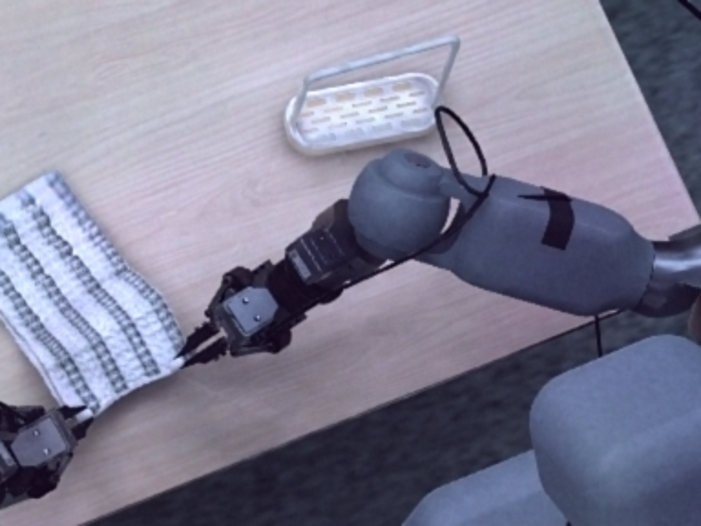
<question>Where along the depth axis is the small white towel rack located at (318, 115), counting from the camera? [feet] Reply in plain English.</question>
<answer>The estimated depth of the small white towel rack located at (318, 115) from the camera is 9.1 feet.</answer>
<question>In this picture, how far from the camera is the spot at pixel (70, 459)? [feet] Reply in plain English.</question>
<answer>From the viewpoint of this photo, the spot at pixel (70, 459) is 8.4 feet away.</answer>
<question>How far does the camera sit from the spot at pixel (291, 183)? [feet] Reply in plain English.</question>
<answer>The depth at the spot at pixel (291, 183) is 9.1 feet.</answer>
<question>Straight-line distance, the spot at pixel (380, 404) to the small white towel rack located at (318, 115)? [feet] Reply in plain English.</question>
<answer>From the spot at pixel (380, 404) to the small white towel rack located at (318, 115) it is 1.0 feet.</answer>
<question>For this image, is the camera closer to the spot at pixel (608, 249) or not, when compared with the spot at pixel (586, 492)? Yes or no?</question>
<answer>no</answer>
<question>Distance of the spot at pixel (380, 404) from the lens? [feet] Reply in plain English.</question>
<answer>The photo places the spot at pixel (380, 404) at a depth of 8.9 feet.</answer>
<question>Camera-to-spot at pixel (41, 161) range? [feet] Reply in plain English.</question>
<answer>The depth of the spot at pixel (41, 161) is 9.0 feet.</answer>
